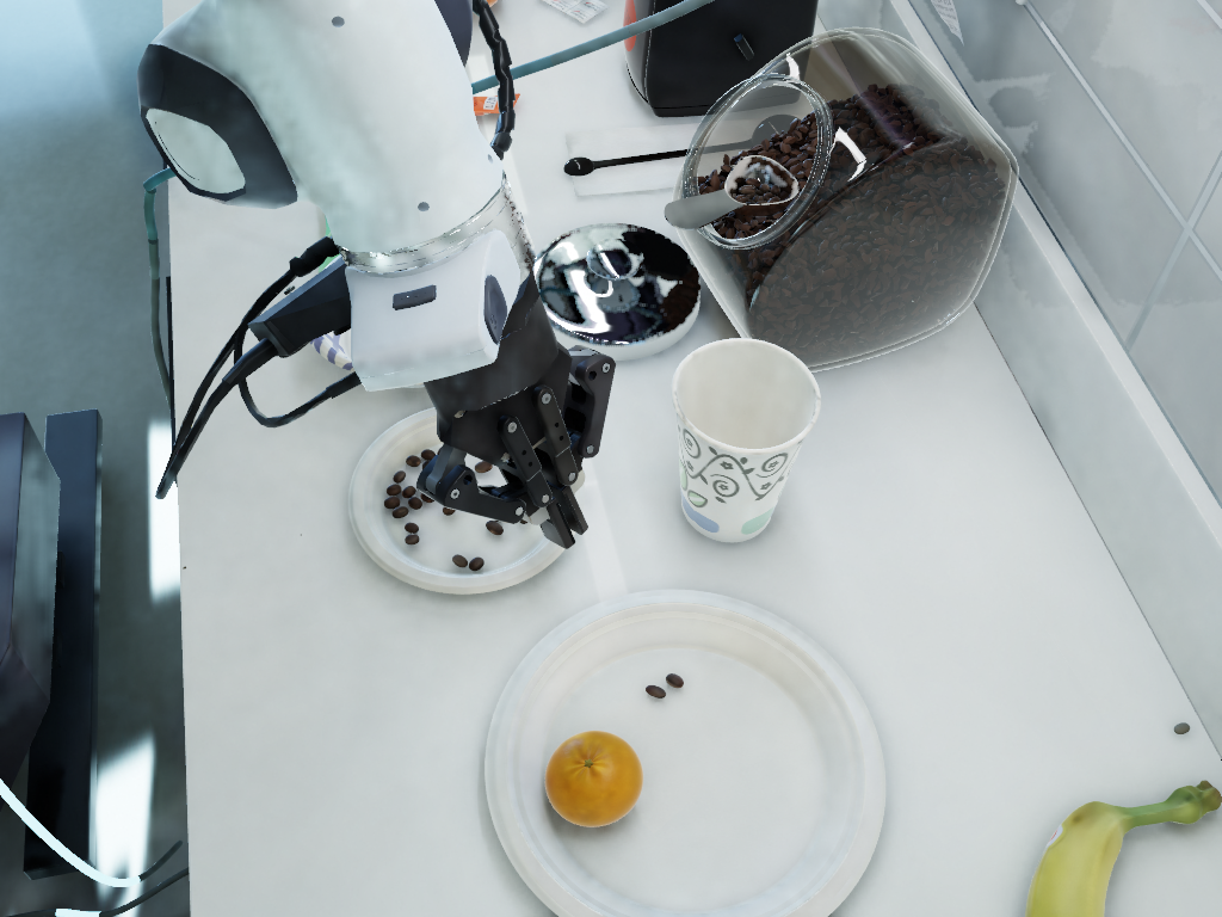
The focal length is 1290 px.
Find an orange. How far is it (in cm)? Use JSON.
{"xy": [586, 791], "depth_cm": 69.2}
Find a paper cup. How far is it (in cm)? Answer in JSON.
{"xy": [738, 383], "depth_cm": 82.2}
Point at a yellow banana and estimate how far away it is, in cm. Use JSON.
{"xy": [1079, 871], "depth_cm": 68.6}
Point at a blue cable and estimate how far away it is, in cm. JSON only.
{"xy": [585, 48], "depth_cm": 90.3}
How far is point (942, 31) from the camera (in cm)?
99.5
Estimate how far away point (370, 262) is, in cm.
59.3
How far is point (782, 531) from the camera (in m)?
0.851
